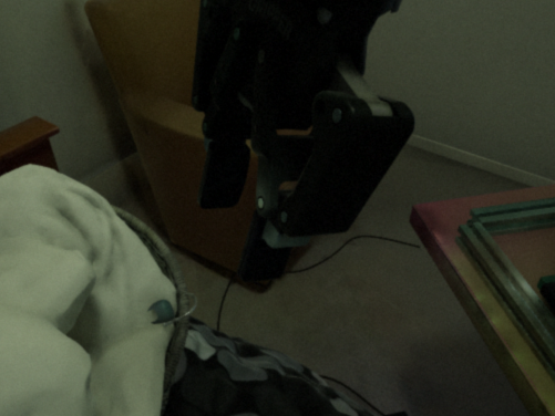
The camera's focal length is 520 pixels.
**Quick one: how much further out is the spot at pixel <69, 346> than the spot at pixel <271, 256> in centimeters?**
8 centimeters.

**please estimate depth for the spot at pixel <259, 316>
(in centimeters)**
173 centimeters.

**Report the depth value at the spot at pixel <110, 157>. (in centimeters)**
208 centimeters.

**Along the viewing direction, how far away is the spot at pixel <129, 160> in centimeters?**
215 centimeters.

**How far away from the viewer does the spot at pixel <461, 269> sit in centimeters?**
83 centimeters.

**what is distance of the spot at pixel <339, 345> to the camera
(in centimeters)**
164 centimeters.

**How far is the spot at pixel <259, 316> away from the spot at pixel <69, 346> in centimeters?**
144 centimeters.

